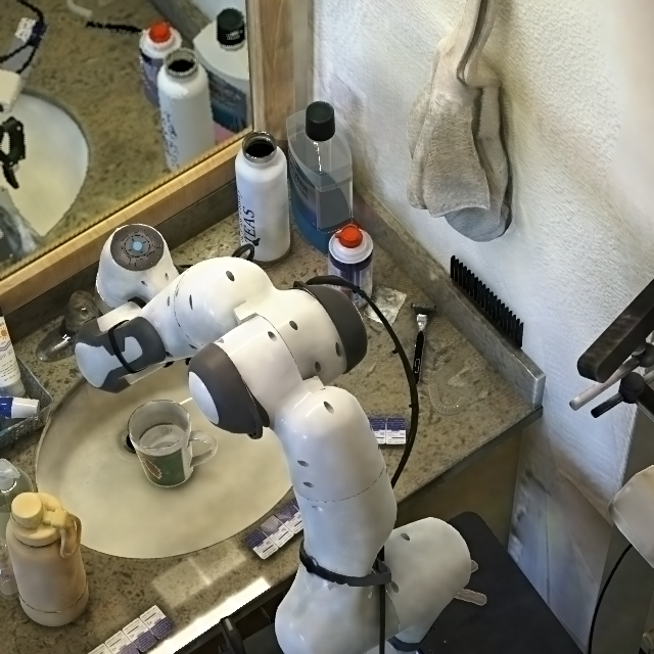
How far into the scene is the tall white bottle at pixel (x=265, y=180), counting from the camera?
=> Approx. 3.41 m.
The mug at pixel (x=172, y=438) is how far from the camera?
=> Approx. 3.52 m.
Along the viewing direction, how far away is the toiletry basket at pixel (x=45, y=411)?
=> Approx. 3.40 m.
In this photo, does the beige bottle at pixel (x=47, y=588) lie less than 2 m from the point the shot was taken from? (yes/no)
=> No.
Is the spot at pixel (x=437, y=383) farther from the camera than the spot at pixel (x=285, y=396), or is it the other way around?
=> The spot at pixel (x=437, y=383).
